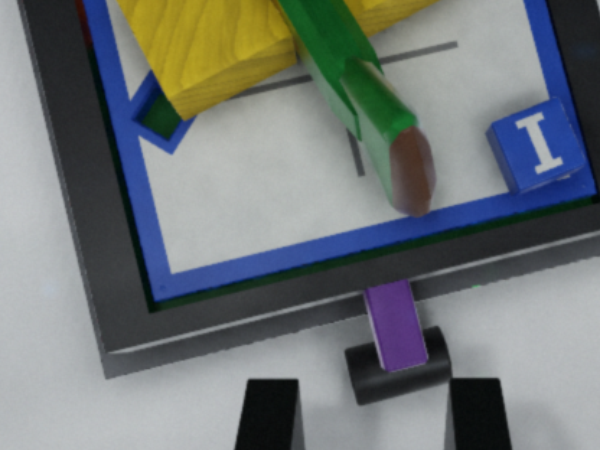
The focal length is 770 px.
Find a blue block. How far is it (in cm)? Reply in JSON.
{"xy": [545, 152], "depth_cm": 16.2}
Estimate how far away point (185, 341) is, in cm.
18.6
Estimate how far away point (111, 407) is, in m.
0.21
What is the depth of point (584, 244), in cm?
19.2
